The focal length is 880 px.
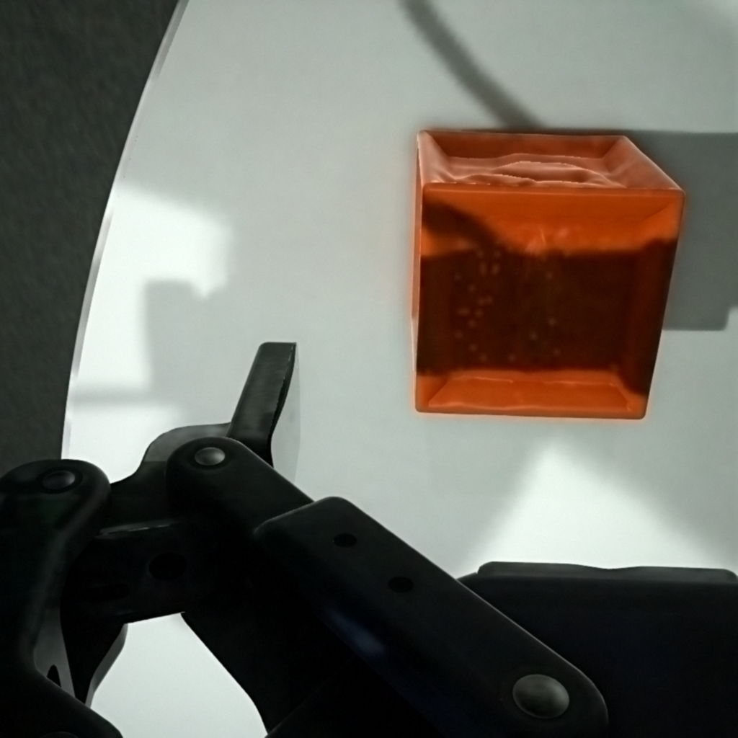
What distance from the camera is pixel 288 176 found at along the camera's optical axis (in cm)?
23.3

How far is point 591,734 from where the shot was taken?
0.073 m

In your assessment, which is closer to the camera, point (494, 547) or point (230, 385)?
point (230, 385)

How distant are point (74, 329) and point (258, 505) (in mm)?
1046

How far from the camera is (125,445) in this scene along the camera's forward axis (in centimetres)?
27.3

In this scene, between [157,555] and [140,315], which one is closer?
[157,555]

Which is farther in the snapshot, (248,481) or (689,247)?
(689,247)

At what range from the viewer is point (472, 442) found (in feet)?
0.883

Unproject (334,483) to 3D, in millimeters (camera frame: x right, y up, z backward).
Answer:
(-11, -36, -277)

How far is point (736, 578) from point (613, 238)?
0.332 ft

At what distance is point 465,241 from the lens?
0.188 meters

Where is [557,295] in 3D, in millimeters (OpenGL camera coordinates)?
(41, 16, -191)

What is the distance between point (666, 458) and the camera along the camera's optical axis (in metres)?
0.270

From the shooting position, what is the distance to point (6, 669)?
8.3cm

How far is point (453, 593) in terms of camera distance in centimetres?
8.7

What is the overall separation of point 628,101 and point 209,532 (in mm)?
167

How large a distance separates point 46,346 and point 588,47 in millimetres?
998
